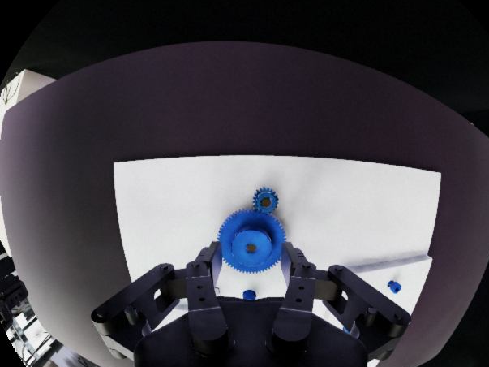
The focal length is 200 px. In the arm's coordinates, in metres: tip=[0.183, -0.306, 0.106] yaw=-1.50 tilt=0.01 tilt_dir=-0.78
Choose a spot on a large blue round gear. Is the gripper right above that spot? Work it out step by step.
Large blue round gear: at (231, 236)
Going straight down, the gripper lands at: (251, 248)
Error right in the picture ≈ -0.018 m
Error up in the picture ≈ 0.007 m
Picture right, in the arm's axes = (cos(yaw), sin(yaw)) = (cos(-1.50), sin(-1.50)) = (0.071, -0.997)
Picture up, in the arm's axes = (-sin(yaw), cos(yaw)) = (0.997, 0.071)
Move = error right * picture right + error up * picture up = -0.018 * (0.071, -0.997) + 0.007 * (0.997, 0.071) = (0.006, 0.018) m
Target = tip + move = (0.183, -0.306) + (0.006, 0.018) = (0.189, -0.288) m
Length of the move = sqrt(0.006^2 + 0.018^2) = 0.019 m
Lined up (within 0.02 m)? 0.019 < 0.02, so yes
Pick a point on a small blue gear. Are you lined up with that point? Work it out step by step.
Small blue gear: at (265, 194)
Going straight down, the gripper lands at: (251, 248)
Error right in the picture ≈ 0.010 m
Error up in the picture ≈ 0.046 m
Picture right, in the arm's axes = (cos(yaw), sin(yaw)) = (cos(-1.50), sin(-1.50)) = (0.071, -0.997)
Picture up, in the arm's axes = (-sin(yaw), cos(yaw)) = (0.997, 0.071)
Move = error right * picture right + error up * picture up = 0.010 * (0.071, -0.997) + 0.046 * (0.997, 0.071) = (0.047, -0.007) m
Target = tip + move = (0.183, -0.306) + (0.047, -0.007) = (0.230, -0.313) m
Length of the move = sqrt(0.047^2 + (-0.007)^2) = 0.048 m
Lined up (within 0.02 m)? 0.048 >= 0.02, so no
